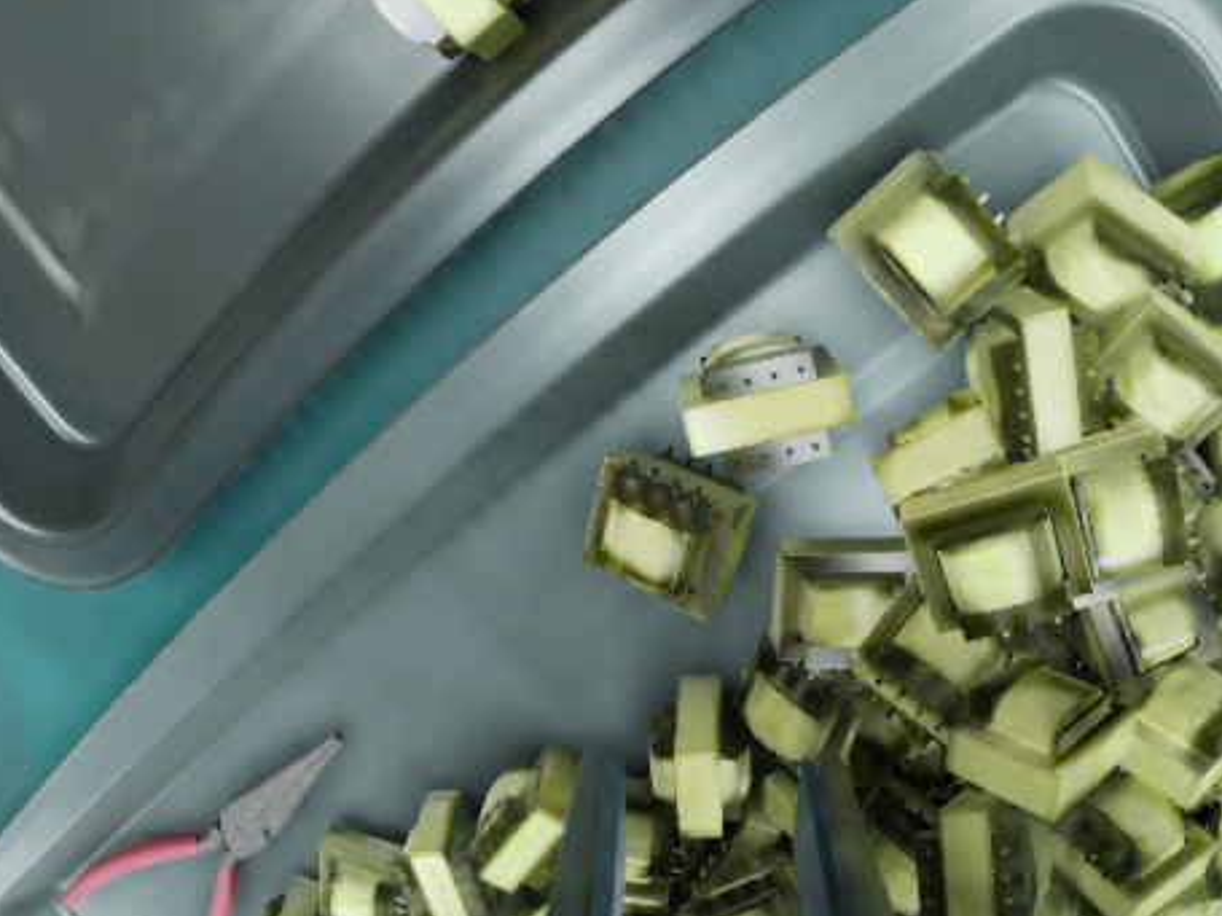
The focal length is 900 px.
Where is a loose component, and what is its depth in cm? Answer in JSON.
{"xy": [696, 740], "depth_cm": 15.6}
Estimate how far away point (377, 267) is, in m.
0.125
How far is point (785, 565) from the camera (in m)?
0.152
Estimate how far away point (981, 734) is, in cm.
12.2
